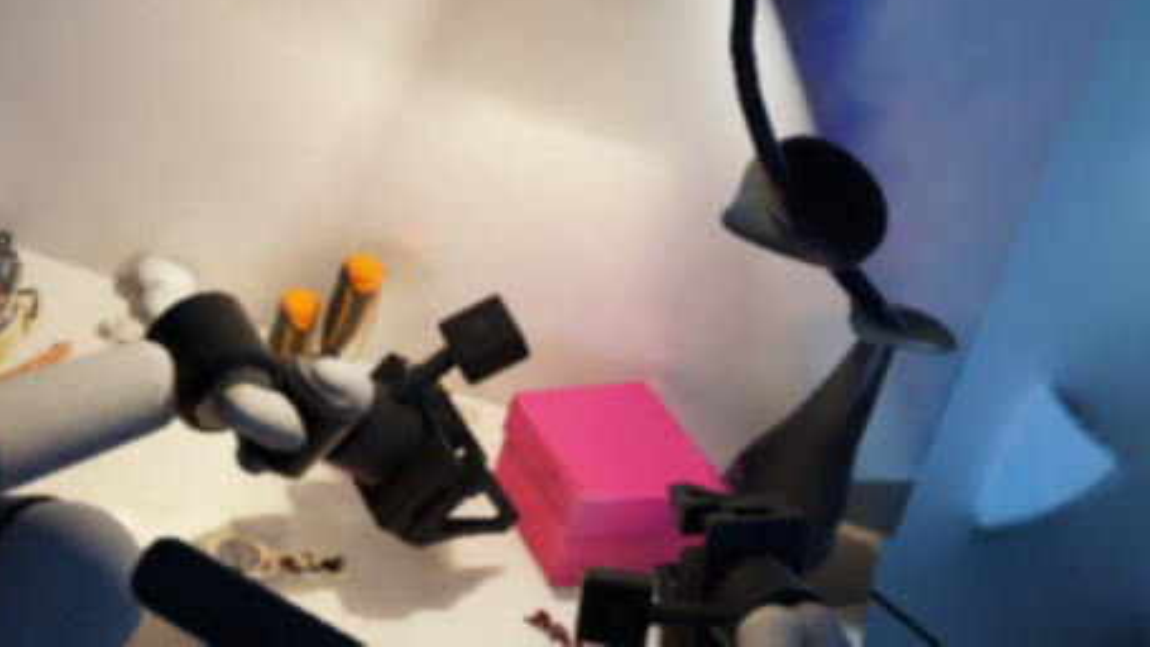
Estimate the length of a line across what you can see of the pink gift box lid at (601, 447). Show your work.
Real size ≈ 11.3 cm
Edges: (562, 389), (660, 533)
Size in the image = sqrt((660 - 562)^2 + (533 - 389)^2) = 174 px
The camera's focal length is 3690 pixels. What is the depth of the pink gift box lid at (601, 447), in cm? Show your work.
Distance from the camera = focal length * real size / size in the image = 3690 * 11.3 / 174 = 239.6 cm
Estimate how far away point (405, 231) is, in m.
2.35
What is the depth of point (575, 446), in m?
2.27
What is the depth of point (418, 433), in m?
2.19
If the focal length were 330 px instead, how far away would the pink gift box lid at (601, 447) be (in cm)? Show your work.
Distance from the camera = focal length * real size / size in the image = 330 * 11.3 / 174 = 21.4 cm
